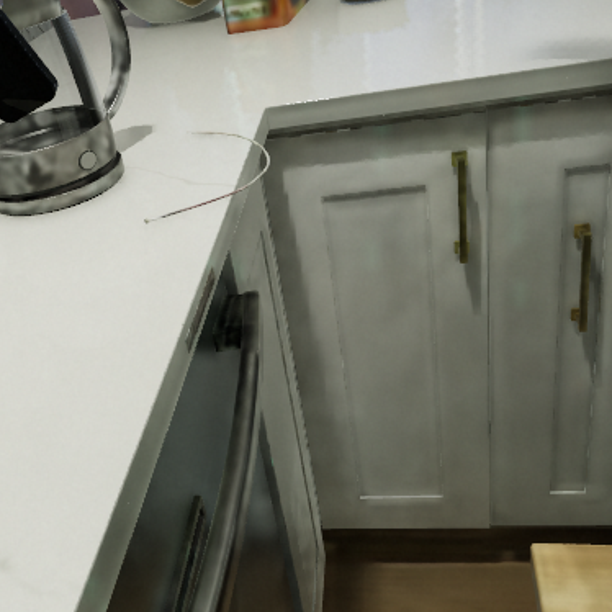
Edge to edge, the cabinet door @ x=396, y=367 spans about 287mm.
